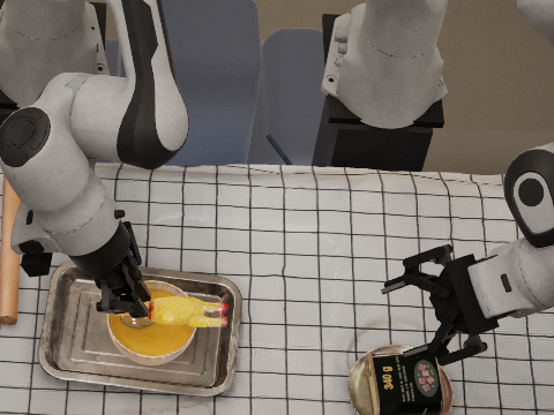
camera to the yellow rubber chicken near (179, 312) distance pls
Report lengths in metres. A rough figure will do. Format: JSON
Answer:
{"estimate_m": 2.1}
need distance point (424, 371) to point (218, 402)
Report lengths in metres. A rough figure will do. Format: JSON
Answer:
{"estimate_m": 0.3}
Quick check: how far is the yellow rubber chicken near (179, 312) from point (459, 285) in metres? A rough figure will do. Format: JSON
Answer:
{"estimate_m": 0.4}
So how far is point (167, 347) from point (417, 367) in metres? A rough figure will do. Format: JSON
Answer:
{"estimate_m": 0.3}
